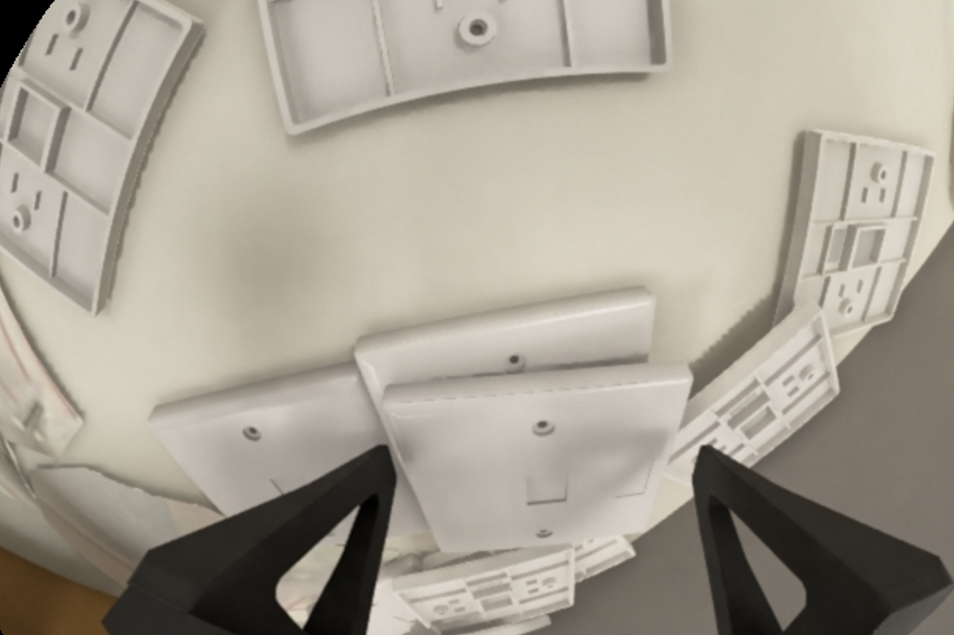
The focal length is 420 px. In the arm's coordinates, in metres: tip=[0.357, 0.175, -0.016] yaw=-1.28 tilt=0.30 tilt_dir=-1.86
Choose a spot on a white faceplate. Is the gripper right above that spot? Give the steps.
White faceplate: at (584, 456)
Where the gripper would land: (537, 446)
Offset right in the image ≈ 0.015 m
Offset up in the image ≈ -0.007 m
Image right, in the arm's axes = (cos(yaw), sin(yaw)) = (cos(-1.28), sin(-1.28)) = (0.287, -0.958)
Image up, in the arm's axes = (-sin(yaw), cos(yaw)) = (0.958, 0.287)
Move = offset right · image right + offset up · image up = 0.015 · (0.287, -0.958) + (-0.007) · (0.958, 0.287) = (-0.002, -0.016) m
Target = tip + move = (0.357, 0.175) + (-0.002, -0.016) = (0.355, 0.159) m
Length of the move = √((-0.002)² + (-0.016)²) = 0.016 m
Lined up (within 0.02 m)? 0.016 < 0.02, so yes
